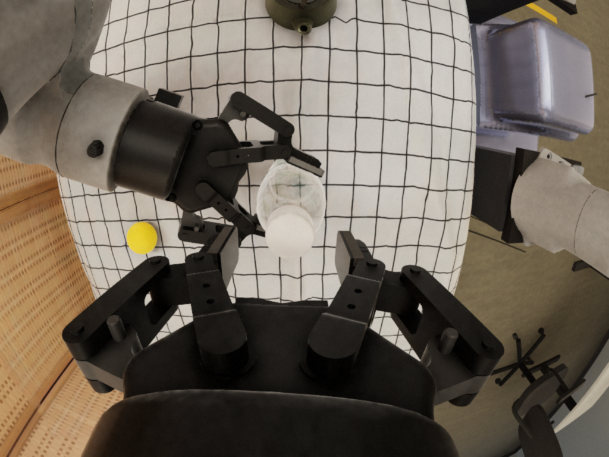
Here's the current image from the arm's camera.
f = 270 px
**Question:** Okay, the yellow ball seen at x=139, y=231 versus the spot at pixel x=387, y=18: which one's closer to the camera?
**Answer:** the spot at pixel x=387, y=18

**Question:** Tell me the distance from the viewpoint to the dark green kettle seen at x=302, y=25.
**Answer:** approx. 25.7 cm

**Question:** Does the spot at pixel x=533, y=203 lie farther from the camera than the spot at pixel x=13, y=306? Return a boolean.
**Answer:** false

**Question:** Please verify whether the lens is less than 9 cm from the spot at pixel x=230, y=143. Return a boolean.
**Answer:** false

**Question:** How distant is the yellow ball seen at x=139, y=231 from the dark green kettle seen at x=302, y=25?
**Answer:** approx. 35.3 cm

